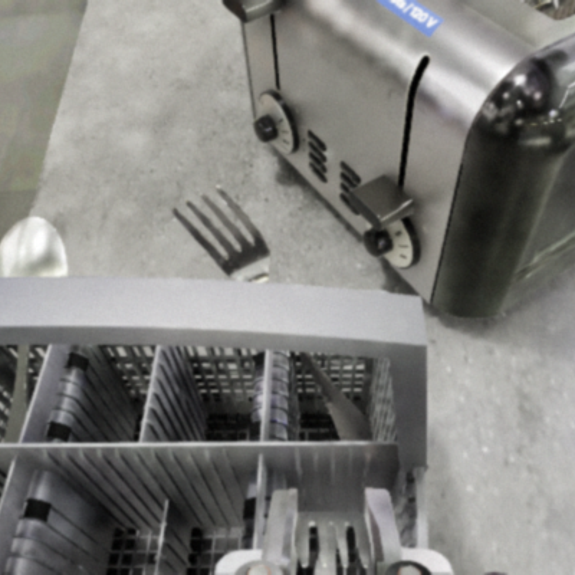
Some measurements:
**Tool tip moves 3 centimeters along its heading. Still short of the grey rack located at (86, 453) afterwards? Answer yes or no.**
yes

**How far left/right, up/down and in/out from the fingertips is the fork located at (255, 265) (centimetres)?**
3.3 centimeters to the left, then 6.5 centimeters up, then 9.7 centimeters forward

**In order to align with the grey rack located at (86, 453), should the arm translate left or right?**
left

